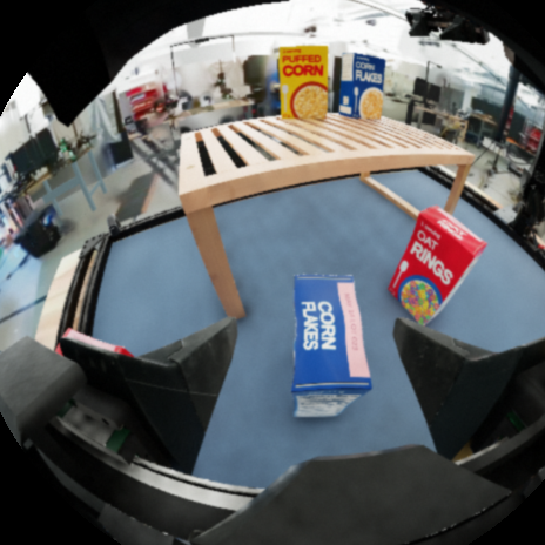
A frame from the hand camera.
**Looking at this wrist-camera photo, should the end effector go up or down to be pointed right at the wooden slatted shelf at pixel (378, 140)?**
Up

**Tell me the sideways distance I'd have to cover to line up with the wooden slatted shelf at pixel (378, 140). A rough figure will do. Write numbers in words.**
Right eight centimetres

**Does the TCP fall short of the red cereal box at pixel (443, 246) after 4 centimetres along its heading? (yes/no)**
Yes

